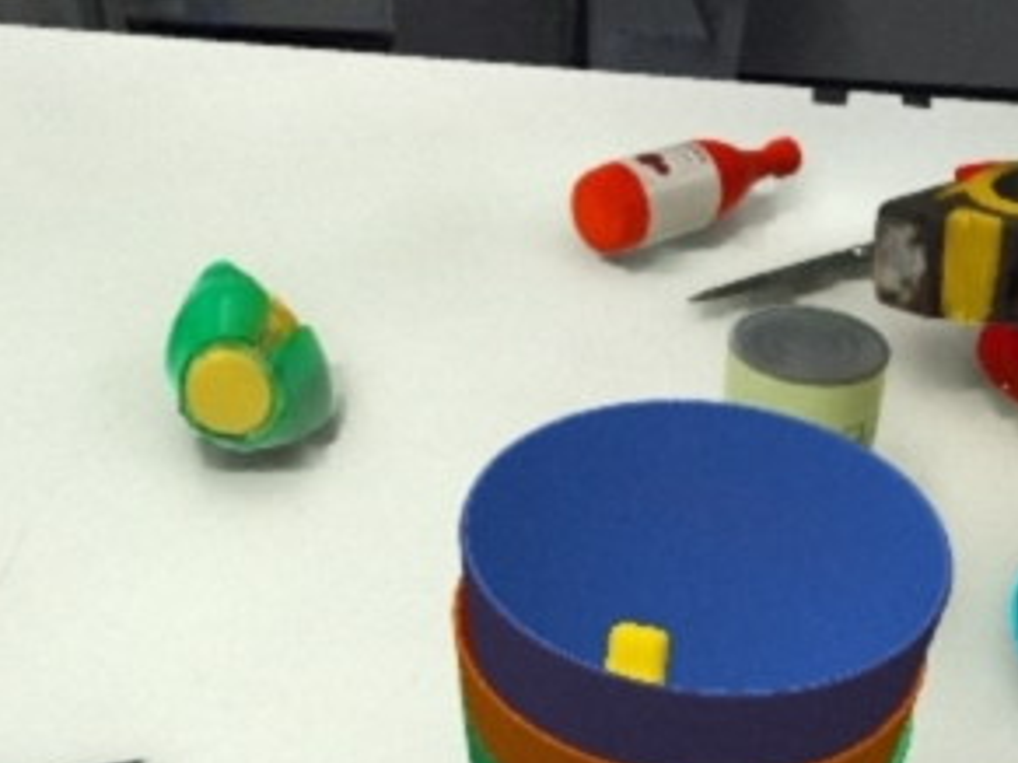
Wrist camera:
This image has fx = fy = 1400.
Q: For my lab report, what is the width of the red sauce bottle at pixel column 620, row 204?
(A) 35 millimetres
(B) 65 millimetres
A: A
Q: Work out whether the red sauce bottle at pixel column 620, row 204 or the blue cup at pixel column 778, row 575 is the more distant one.
(A) the blue cup
(B) the red sauce bottle
A: B
Q: For the log: distance between the blue cup at pixel column 778, row 575 and the red sauce bottle at pixel column 620, row 204?
(A) 187 millimetres
(B) 302 millimetres
A: B
